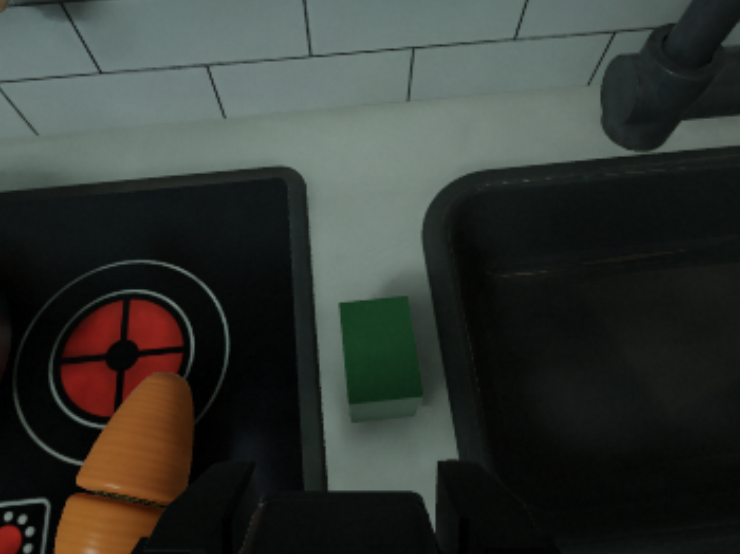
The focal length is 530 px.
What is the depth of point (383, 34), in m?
0.244
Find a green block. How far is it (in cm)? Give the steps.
Position in the image: (387, 320)
Edge pixels: (374, 298), (387, 418)
Span in the image = √((387 - 374)² + (418 - 298)²) = 121 px
True span ≈ 4.7 cm
Distance = focal length · true span / span in the image = 530 · 4.7 / 121 = 20.6 cm
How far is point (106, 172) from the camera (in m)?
0.269
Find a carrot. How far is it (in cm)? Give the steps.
Position in the image: (159, 415)
Edge pixels: (105, 427), (192, 445)
Span in the image = √((192 - 105)² + (445 - 427)²) = 89 px
True span ≈ 3.0 cm
Distance = focal length · true span / span in the image = 530 · 3.0 / 89 = 17.9 cm
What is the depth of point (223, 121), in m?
0.282
